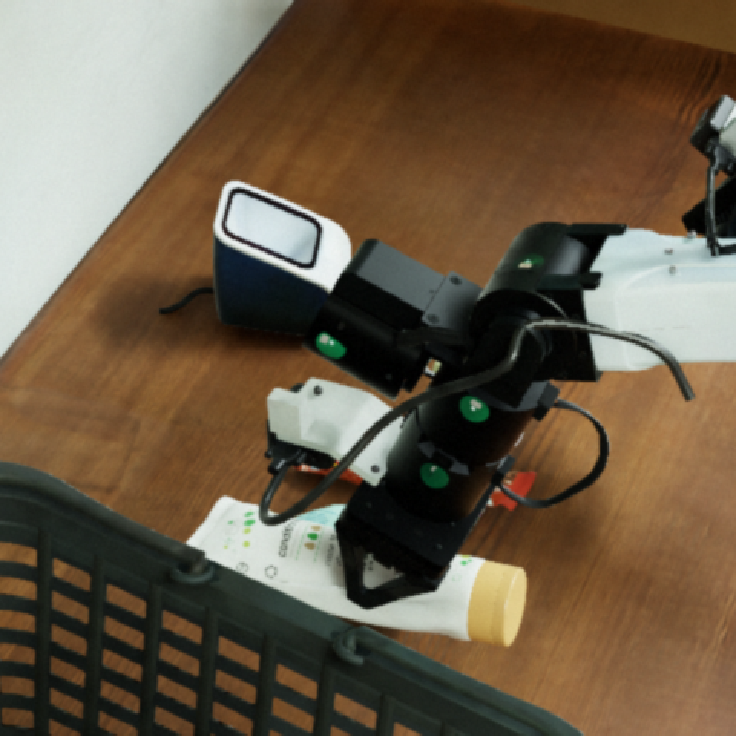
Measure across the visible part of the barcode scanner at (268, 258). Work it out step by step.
Actual size ≈ 11.0 cm
Opposite edges: (233, 325), (296, 205)
Size in pixels = √((296 − 233)² + (325 − 205)²) = 136 px
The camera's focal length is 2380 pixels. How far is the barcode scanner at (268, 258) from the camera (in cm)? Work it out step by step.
Distance from the camera = focal length × actual size ÷ size in pixels = 2380 × 11.0 ÷ 136 = 192.5 cm
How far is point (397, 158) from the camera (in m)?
2.098
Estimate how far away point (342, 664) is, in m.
1.209
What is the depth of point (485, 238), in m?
2.007
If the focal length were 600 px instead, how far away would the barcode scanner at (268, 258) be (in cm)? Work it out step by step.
Distance from the camera = focal length × actual size ÷ size in pixels = 600 × 11.0 ÷ 136 = 48.5 cm
